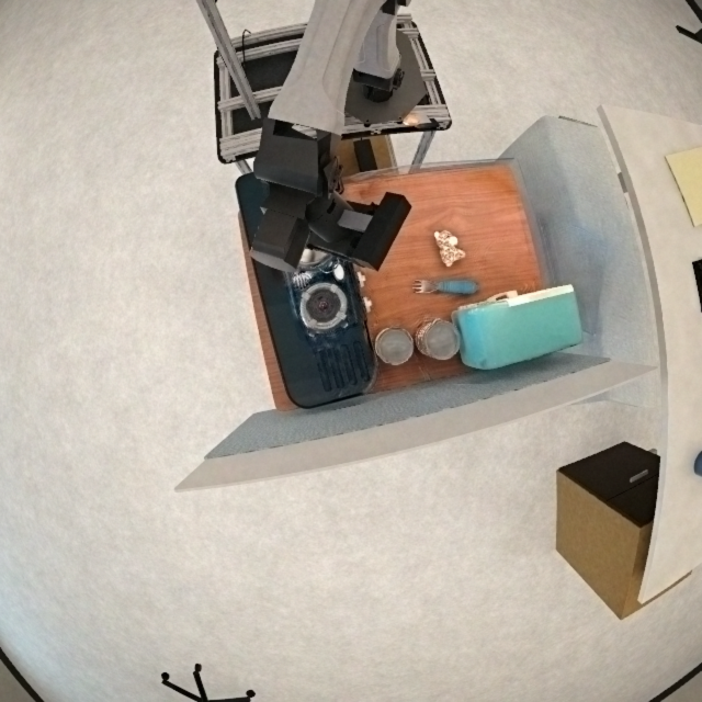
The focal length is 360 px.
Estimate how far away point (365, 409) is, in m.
0.60
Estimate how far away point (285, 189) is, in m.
0.35
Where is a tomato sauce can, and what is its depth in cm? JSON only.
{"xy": [436, 346], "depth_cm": 61.1}
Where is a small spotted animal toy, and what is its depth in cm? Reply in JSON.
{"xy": [445, 244], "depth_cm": 64.7}
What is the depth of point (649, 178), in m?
0.64
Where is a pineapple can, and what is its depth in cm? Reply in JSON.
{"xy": [392, 350], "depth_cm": 63.7}
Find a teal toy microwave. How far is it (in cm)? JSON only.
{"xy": [514, 340], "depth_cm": 53.0}
